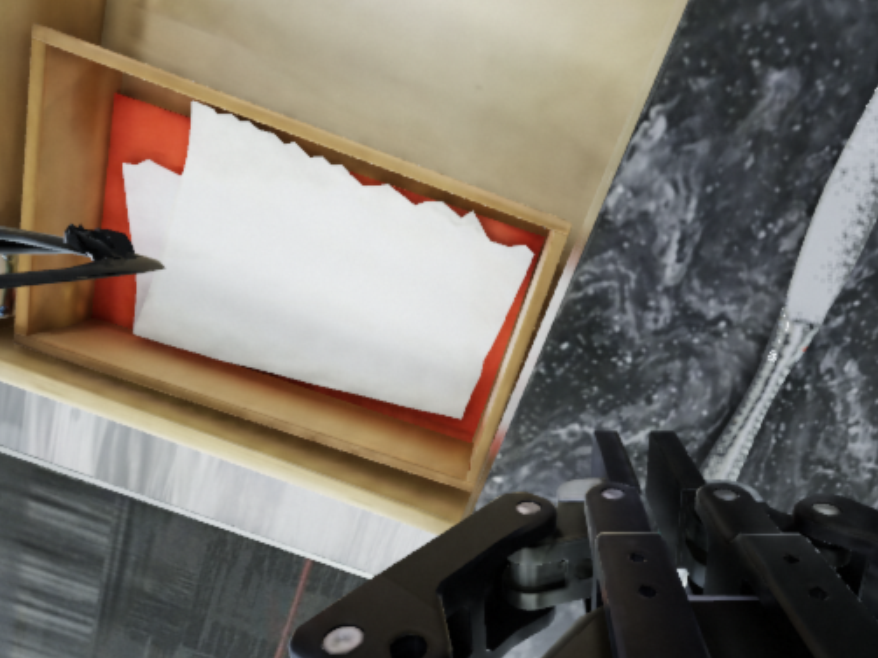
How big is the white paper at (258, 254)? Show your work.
Real size ≈ 22.0 cm
Opposite edges: (126, 201), (491, 347)
Apparent size = sqrt((491 - 126)^2 + (347 - 201)^2) = 393 px
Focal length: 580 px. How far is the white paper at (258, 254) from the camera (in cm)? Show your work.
Distance from the camera = focal length * real size / apparent size = 580 * 22.0 / 393 = 32.5 cm
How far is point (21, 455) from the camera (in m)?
1.195
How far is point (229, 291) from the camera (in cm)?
34.4
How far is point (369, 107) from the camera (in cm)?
32.1
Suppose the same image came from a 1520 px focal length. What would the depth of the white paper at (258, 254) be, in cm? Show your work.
Distance from the camera = focal length * real size / apparent size = 1520 * 22.0 / 393 = 85.1 cm
